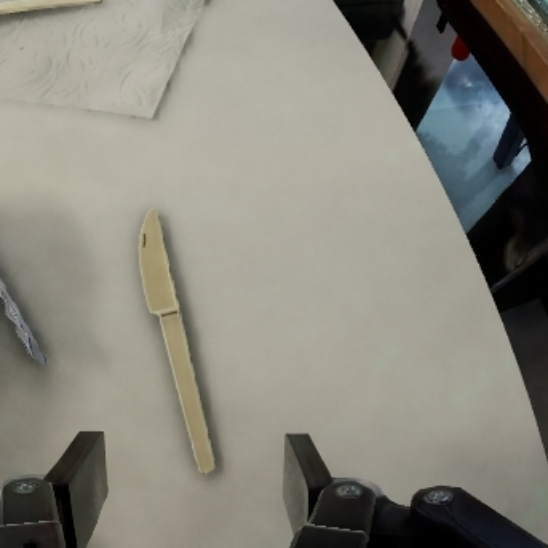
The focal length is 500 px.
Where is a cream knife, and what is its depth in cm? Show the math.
Location: (155, 280)
Edge pixels: (143, 221), (201, 472)
Size in the image = sqrt((201 - 143)^2 + (472 - 221)^2) = 258 px
Physical size: about 13.9 cm
Depth = focal length * physical size / size in the image = 500 * 13.9 / 258 = 26.9 cm
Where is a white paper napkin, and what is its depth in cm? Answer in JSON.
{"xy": [93, 51], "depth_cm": 32.6}
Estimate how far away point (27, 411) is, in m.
0.25
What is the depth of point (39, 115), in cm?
31.0
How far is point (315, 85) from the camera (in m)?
0.31
